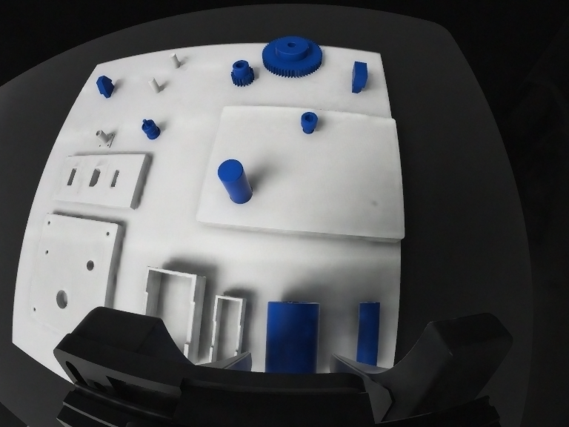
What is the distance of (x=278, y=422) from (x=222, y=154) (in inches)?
7.54

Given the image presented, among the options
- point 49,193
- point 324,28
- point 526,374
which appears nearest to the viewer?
point 526,374

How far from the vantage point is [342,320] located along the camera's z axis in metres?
0.17

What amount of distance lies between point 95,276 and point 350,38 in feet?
1.21

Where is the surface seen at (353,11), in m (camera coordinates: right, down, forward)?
(0.098, -0.288, 0.293)

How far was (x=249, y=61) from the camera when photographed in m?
0.25

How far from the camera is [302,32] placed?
275mm

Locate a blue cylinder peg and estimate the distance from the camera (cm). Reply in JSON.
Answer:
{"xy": [231, 181], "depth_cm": 15.2}

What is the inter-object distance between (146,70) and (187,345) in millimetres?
297

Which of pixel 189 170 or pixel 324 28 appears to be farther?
pixel 324 28

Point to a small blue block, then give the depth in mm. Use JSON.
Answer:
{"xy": [359, 70], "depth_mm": 209}

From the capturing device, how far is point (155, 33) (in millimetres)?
295

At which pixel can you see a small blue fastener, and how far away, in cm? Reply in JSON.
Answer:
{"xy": [306, 120], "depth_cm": 18.9}

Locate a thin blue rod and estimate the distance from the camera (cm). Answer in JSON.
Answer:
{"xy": [367, 348], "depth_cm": 15.1}

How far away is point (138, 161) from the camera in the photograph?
0.21 meters

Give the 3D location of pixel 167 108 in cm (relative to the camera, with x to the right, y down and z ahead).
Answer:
(-11.8, -10.5, 23.4)

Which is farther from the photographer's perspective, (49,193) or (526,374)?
(49,193)

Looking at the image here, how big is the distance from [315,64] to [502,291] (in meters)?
0.28

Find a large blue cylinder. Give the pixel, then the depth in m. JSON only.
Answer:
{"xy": [290, 341], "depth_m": 0.139}

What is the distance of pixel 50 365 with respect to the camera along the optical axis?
0.16 metres

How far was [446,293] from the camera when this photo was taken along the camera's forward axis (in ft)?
0.59

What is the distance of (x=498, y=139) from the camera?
0.22 meters
